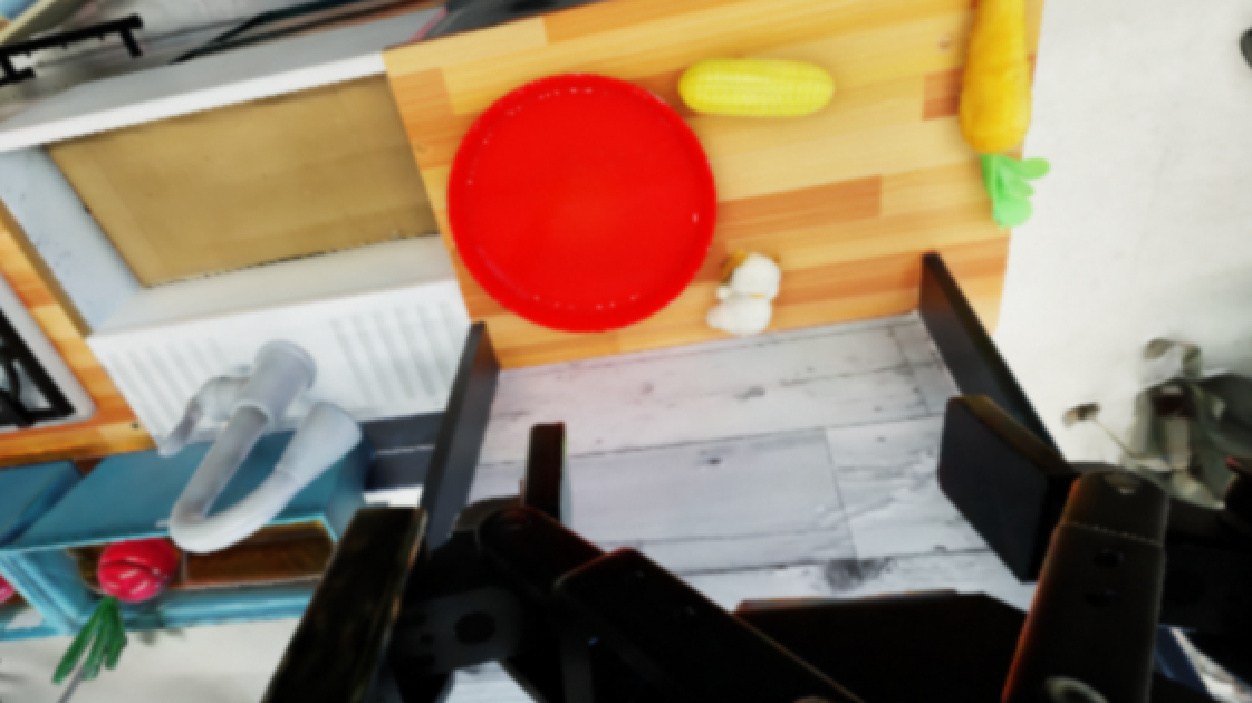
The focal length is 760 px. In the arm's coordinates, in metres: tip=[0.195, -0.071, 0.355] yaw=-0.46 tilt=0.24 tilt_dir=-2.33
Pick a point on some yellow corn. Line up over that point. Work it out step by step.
Yellow corn: at (766, 99)
Where the gripper would land: (676, 48)
Gap right in the image ≈ 0.052 m
Gap up in the image ≈ -0.024 m
Image right, in the arm's axes = (cos(yaw), sin(yaw)) = (cos(-0.46), sin(-0.46)) = (0.896, -0.444)
Image up, in the arm's axes = (-sin(yaw), cos(yaw)) = (0.444, 0.896)
Move = gap right · image right + gap up · image up = 0.052 · (0.896, -0.444) + (-0.024) · (0.444, 0.896) = (0.036, -0.045) m
Target = tip + move = (0.195, -0.071) + (0.036, -0.045) = (0.231, -0.116) m
Distance to move = √(0.036² + (-0.045)²) = 0.058 m
Lined up before moving (within 0.02 m)? 0.058 ≥ 0.02, so no
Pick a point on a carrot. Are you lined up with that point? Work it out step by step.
Carrot: at (989, 126)
Where the gripper would land: (676, 48)
Gap right in the image ≈ 0.183 m
Gap up in the image ≈ -0.045 m
Image right, in the arm's axes = (cos(yaw), sin(yaw)) = (cos(-0.46), sin(-0.46)) = (0.896, -0.444)
Image up, in the arm's axes = (-sin(yaw), cos(yaw)) = (0.444, 0.896)
Move = gap right · image right + gap up · image up = 0.183 · (0.896, -0.444) + (-0.045) · (0.444, 0.896) = (0.144, -0.122) m
Target = tip + move = (0.195, -0.071) + (0.144, -0.122) = (0.339, -0.193) m
Distance to move = √(0.144² + (-0.122)²) = 0.189 m
Lined up (within 0.02 m)? 0.189 ≥ 0.02, so no
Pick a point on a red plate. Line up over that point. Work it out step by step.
Red plate: at (583, 233)
Where the gripper would land: (676, 48)
Gap right in the image ≈ -0.066 m
Gap up in the image ≈ -0.115 m
Image right, in the arm's axes = (cos(yaw), sin(yaw)) = (cos(-0.46), sin(-0.46)) = (0.896, -0.444)
Image up, in the arm's axes = (-sin(yaw), cos(yaw)) = (0.444, 0.896)
Move = gap right · image right + gap up · image up = -0.066 · (0.896, -0.444) + (-0.115) · (0.444, 0.896) = (-0.110, -0.074) m
Target = tip + move = (0.195, -0.071) + (-0.110, -0.074) = (0.085, -0.145) m
Distance to move = √((-0.110)² + (-0.074)²) = 0.133 m
Lined up before moving (within 0.02 m)? 0.133 ≥ 0.02, so no
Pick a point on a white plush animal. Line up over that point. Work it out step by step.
White plush animal: at (739, 318)
Where the gripper would land: (676, 48)
Gap right in the image ≈ 0.044 m
Gap up in the image ≈ -0.170 m
Image right, in the arm's axes = (cos(yaw), sin(yaw)) = (cos(-0.46), sin(-0.46)) = (0.896, -0.444)
Image up, in the arm's axes = (-sin(yaw), cos(yaw)) = (0.444, 0.896)
Move = gap right · image right + gap up · image up = 0.044 · (0.896, -0.444) + (-0.170) · (0.444, 0.896) = (-0.036, -0.172) m
Target = tip + move = (0.195, -0.071) + (-0.036, -0.172) = (0.159, -0.243) m
Distance to move = √((-0.036)² + (-0.172)²) = 0.176 m
Lined up before moving (within 0.02 m)? 0.176 ≥ 0.02, so no
